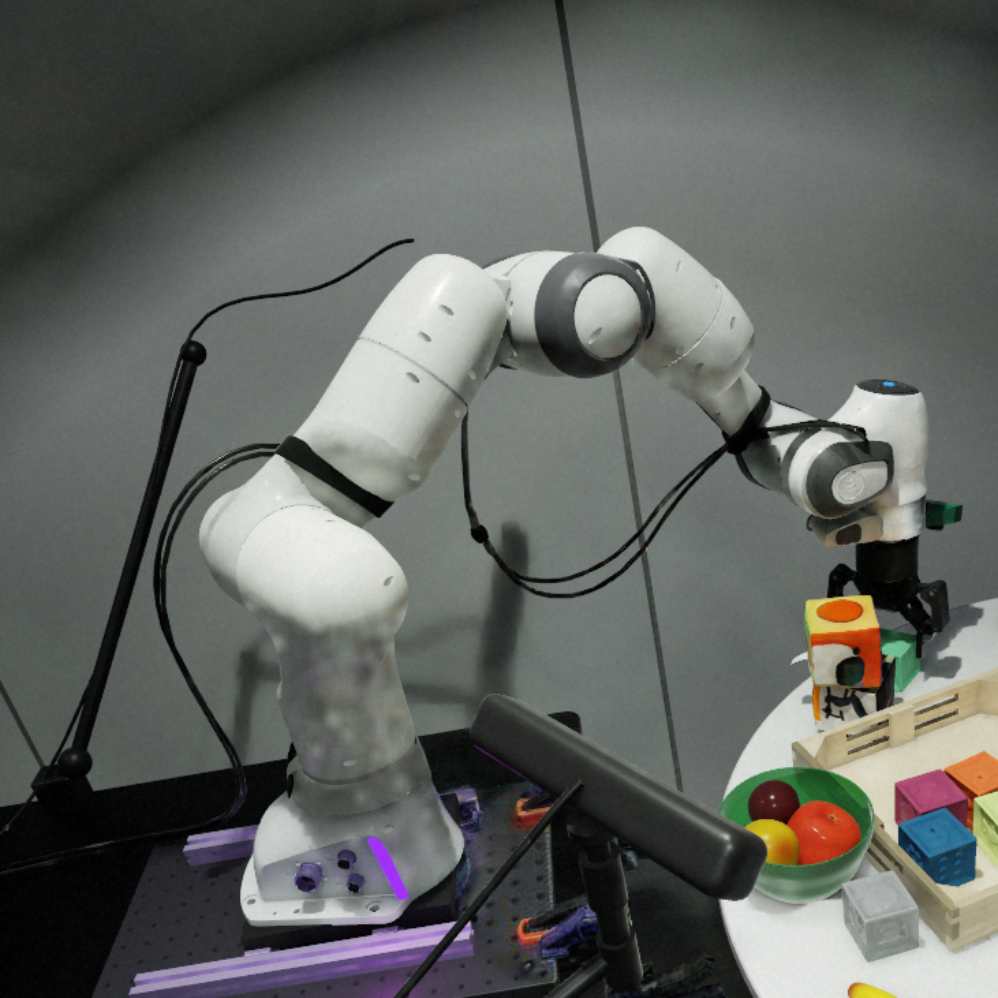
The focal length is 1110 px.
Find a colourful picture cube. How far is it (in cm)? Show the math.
Pixel: (852, 651)
Edge pixels: (840, 596), (846, 686)
Size in pixels = sqrt((846 - 840)^2 + (686 - 596)^2) = 90 px
True size ≈ 10.6 cm
Distance from the camera = focal length * true size / size in pixels = 1110 * 10.6 / 90 = 130.7 cm
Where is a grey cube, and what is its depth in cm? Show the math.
Pixel: (882, 919)
Edge pixels: (869, 876), (893, 955)
Size in pixels = sqrt((893 - 869)^2 + (955 - 876)^2) = 83 px
True size ≈ 7.5 cm
Distance from the camera = focal length * true size / size in pixels = 1110 * 7.5 / 83 = 100.3 cm
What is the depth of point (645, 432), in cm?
191.2
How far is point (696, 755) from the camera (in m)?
2.28
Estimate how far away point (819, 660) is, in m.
1.26
